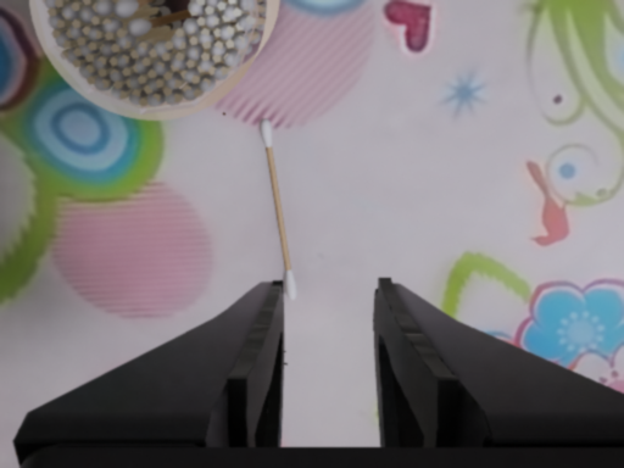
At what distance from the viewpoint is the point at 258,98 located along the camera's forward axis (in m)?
0.24

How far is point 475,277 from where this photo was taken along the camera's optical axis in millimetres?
264

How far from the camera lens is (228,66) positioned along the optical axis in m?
0.18

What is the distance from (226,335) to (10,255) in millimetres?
182

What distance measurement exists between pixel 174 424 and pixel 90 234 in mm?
194

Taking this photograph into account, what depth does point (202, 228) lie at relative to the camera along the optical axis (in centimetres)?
25.9

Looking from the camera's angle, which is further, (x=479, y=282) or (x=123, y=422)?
(x=479, y=282)

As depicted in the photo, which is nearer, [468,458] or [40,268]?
[468,458]

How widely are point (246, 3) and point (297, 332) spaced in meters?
0.14

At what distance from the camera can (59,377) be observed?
282 mm

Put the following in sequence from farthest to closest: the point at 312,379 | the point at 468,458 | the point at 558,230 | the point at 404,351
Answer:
the point at 312,379, the point at 558,230, the point at 404,351, the point at 468,458

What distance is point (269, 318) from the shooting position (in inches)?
4.68

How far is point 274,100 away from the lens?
0.800ft

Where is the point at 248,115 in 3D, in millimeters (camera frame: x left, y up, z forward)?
(21, 40, 246)

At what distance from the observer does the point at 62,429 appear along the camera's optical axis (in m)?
0.08

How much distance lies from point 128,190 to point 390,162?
0.09m

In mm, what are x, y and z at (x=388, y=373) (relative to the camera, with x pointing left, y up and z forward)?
(-15, -27, 144)

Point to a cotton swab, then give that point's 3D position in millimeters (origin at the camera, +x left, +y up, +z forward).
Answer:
[268,134], at (14, 33, 245)
